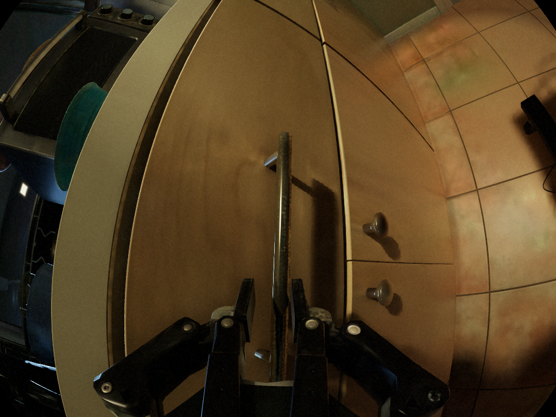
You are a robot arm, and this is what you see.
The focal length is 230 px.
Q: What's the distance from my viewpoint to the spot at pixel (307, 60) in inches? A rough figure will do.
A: 11 inches
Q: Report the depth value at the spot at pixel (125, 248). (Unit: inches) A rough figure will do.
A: 5 inches
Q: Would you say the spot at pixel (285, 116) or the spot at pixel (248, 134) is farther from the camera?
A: The spot at pixel (285, 116)
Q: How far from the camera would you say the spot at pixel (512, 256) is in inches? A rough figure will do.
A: 17 inches
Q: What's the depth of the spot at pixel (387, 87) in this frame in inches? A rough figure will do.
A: 20 inches
